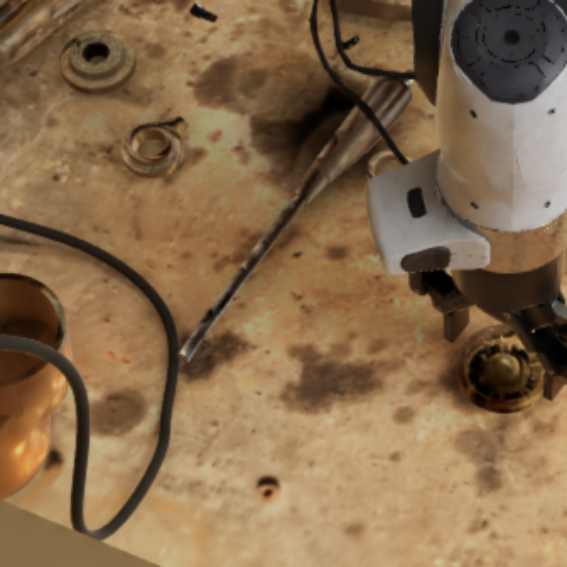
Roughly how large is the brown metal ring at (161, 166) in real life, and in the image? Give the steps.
Real size ≈ 4.5 cm
Edge pixels: (121, 156), (181, 144)
Apparent size = √((181 − 121)² + (156 − 144)²) = 61 px
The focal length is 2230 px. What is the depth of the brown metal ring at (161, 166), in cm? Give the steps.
Distance = focal length × real size ÷ apparent size = 2230 × 4.5 ÷ 61 = 164.5 cm
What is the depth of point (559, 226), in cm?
135.8
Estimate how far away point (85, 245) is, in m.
1.60
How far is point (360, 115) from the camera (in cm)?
164.1
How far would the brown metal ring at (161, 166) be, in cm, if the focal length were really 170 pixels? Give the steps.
Distance = focal length × real size ÷ apparent size = 170 × 4.5 ÷ 61 = 12.5 cm
